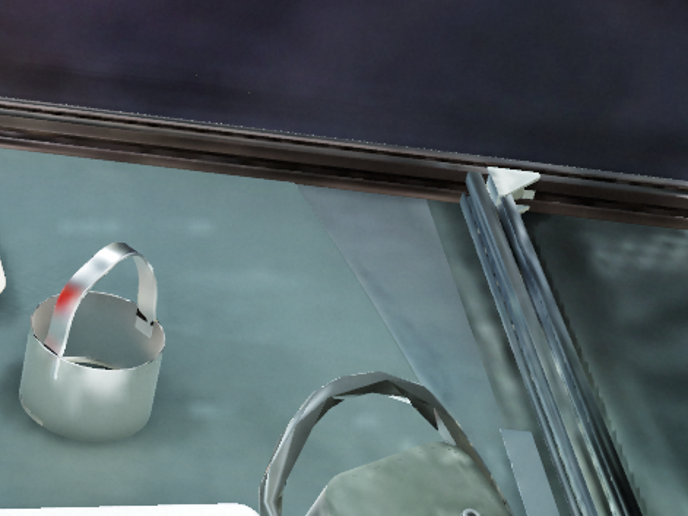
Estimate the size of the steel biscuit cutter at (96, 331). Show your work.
Physical size ~ 8.0 cm
Opposite edges: (80, 439), (111, 242)
Apparent size = sqrt((111 - 80)**2 + (439 - 242)**2) = 199 px
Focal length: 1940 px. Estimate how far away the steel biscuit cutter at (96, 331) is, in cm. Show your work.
Distance from the camera = focal length * physical size / apparent size = 1940 * 8.0 / 199 = 78.0 cm
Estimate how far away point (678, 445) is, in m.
0.855
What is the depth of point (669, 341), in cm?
93.1
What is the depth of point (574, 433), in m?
0.811
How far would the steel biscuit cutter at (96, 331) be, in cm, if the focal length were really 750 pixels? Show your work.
Distance from the camera = focal length * physical size / apparent size = 750 * 8.0 / 199 = 30.2 cm
